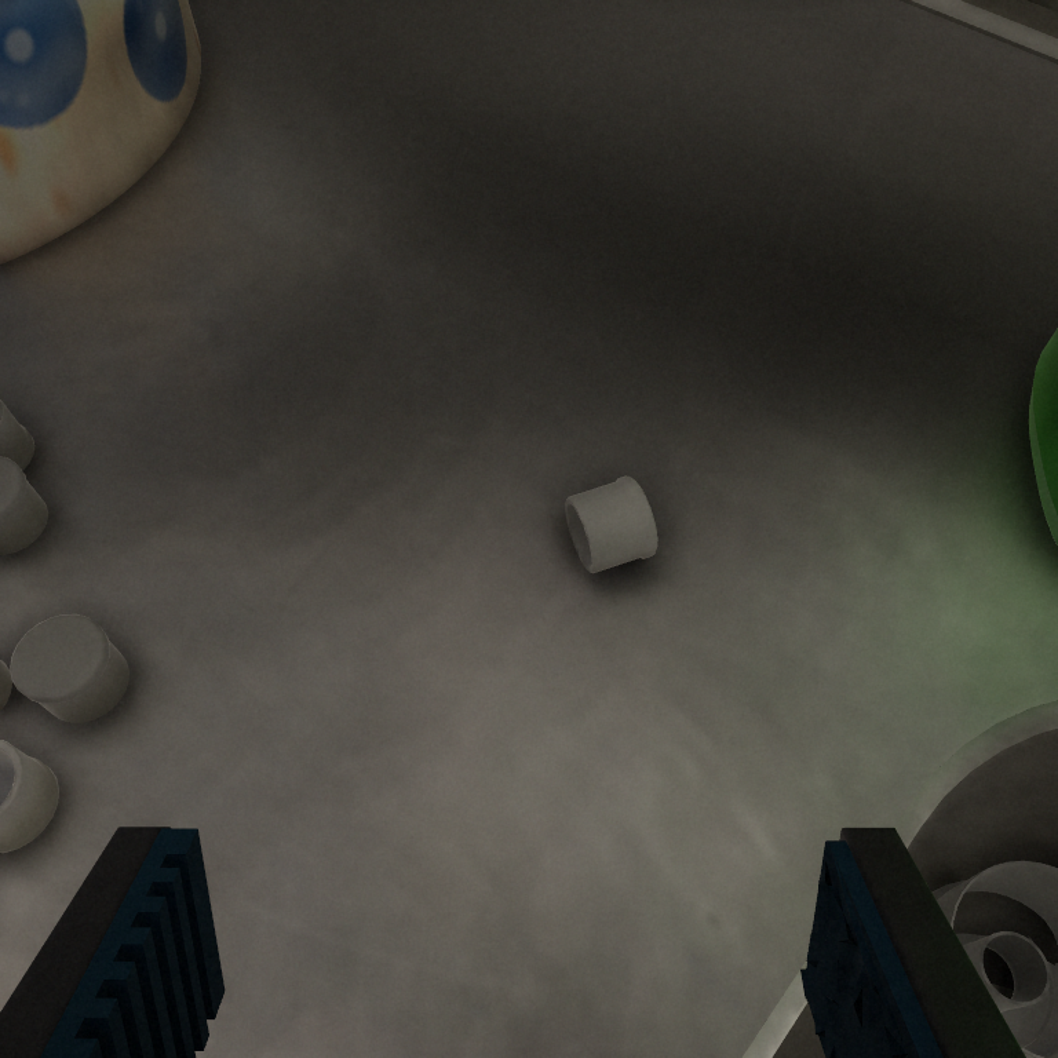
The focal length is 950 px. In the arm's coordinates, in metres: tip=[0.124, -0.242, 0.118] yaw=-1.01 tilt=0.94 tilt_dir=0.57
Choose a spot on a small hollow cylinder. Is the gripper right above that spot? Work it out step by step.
Small hollow cylinder: at (621, 504)
Going straight down, the gripper lands at: (521, 998)
Offset right in the image ≈ 0.023 m
Offset up in the image ≈ 0.102 m
Image right, in the arm's axes = (cos(yaw), sin(yaw)) = (cos(-1.01), sin(-1.01)) = (0.532, -0.847)
Image up, in the arm's axes = (-sin(yaw), cos(yaw)) = (0.847, 0.532)
Move = offset right × image right + offset up × image up = 0.023 × (0.532, -0.847) + 0.102 × (0.847, 0.532) = (0.099, 0.035) m
Goal = tip + move = (0.124, -0.242) + (0.099, 0.035) = (0.223, -0.207) m
Distance to move = √(0.099² + 0.035²) = 0.105 m
Lined up (within 0.02 m)? 0.105 ≥ 0.02, so no
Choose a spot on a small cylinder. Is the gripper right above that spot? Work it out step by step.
Small cylinder: at (57, 675)
Going straight down, the gripper lands at: (521, 998)
Offset right in the image ≈ -0.100 m
Offset up in the image ≈ 0.062 m
Image right, in the arm's axes = (cos(yaw), sin(yaw)) = (cos(-1.01), sin(-1.01)) = (0.532, -0.847)
Image up, in the arm's axes = (-sin(yaw), cos(yaw)) = (0.847, 0.532)
Move = offset right × image right + offset up × image up = -0.100 × (0.532, -0.847) + 0.062 × (0.847, 0.532) = (-0.001, 0.118) m
Goal = tip + move = (0.124, -0.242) + (-0.001, 0.118) = (0.123, -0.124) m
Distance to move = √((-0.001)² + 0.118²) = 0.118 m
Lined up (within 0.02 m)? 0.118 ≥ 0.02, so no
